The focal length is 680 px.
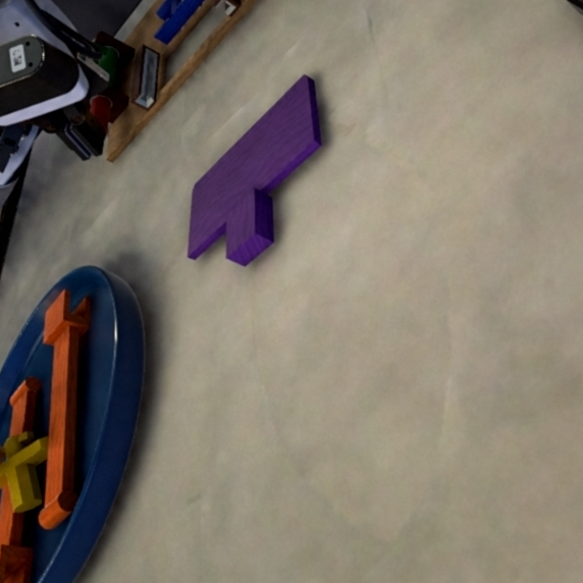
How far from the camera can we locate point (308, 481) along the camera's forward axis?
313mm

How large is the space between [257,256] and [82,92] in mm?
254

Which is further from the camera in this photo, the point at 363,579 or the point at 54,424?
the point at 54,424

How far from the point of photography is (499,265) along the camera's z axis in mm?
261

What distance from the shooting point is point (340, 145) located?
1.215ft

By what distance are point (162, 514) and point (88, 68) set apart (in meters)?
0.351

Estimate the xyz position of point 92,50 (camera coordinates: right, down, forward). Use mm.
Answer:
(-141, -171, 474)

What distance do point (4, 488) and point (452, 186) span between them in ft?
1.349

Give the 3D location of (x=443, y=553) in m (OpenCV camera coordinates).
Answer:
(0.053, 0.090, 0.247)

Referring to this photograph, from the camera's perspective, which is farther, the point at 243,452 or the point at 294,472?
the point at 243,452

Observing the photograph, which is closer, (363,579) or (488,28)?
(363,579)

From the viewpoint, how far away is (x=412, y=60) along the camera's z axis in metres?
0.342

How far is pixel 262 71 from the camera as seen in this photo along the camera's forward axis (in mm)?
475

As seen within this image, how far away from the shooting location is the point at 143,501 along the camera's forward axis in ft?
1.379

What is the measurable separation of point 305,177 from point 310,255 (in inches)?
2.10

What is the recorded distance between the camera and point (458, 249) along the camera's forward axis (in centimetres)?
28.1

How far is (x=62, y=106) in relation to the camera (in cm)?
55.8
